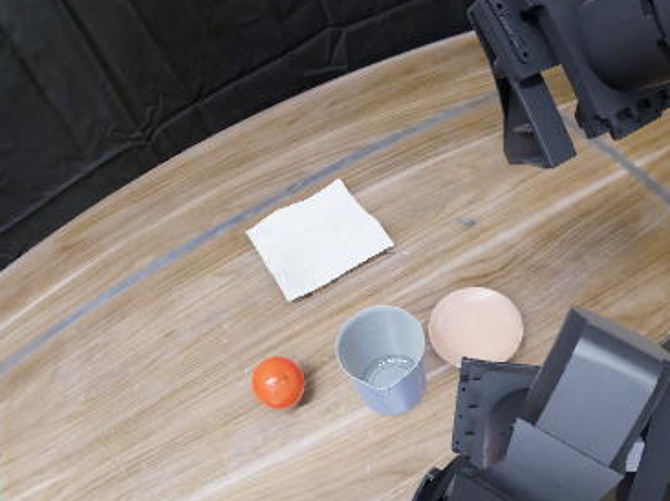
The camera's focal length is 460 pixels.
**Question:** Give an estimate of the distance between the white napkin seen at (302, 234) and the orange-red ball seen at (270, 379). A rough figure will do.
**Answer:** approx 9 inches

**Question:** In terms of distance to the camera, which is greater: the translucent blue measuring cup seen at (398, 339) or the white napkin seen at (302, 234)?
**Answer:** The white napkin is further.

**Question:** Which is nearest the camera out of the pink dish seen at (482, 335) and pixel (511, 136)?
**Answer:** That's pixel (511, 136).

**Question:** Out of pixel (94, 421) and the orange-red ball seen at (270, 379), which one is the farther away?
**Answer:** Pixel (94, 421), I'd say.

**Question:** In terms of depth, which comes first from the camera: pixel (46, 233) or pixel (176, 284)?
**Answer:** It's pixel (176, 284).

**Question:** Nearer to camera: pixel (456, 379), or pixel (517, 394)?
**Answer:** Pixel (517, 394) is closer.

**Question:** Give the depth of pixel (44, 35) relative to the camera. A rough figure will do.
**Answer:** Estimated at 23 inches.

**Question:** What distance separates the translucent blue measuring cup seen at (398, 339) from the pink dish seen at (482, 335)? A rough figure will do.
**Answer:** Just about 4 inches.

